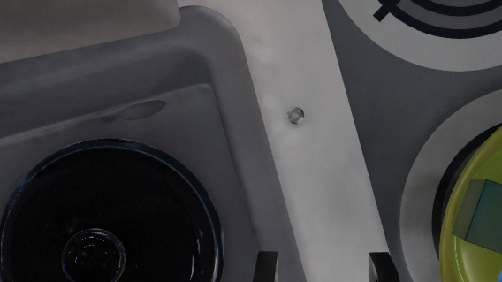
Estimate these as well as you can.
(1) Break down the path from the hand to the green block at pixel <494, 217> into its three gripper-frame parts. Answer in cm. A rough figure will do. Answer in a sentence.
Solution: The displacement from the fingertips to the green block at pixel <494, 217> in the end-effector frame is 7cm to the right, 1cm up and 3cm forward.
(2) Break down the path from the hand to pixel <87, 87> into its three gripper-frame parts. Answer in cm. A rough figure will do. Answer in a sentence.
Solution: The displacement from the fingertips to pixel <87, 87> in the end-effector frame is 11cm to the left, 5cm up and 9cm forward.
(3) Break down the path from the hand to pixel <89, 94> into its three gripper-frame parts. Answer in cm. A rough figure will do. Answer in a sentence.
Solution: The displacement from the fingertips to pixel <89, 94> in the end-effector frame is 11cm to the left, 5cm up and 10cm forward.
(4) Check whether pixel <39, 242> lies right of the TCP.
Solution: No
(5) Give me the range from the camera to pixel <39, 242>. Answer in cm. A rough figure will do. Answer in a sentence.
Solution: The distance from the camera to pixel <39, 242> is 32cm.
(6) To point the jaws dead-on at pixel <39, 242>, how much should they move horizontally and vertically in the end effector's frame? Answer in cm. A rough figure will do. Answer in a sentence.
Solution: To line the gripper up with pixel <39, 242> in its own frame, it should move 15cm to the left and 3cm down.
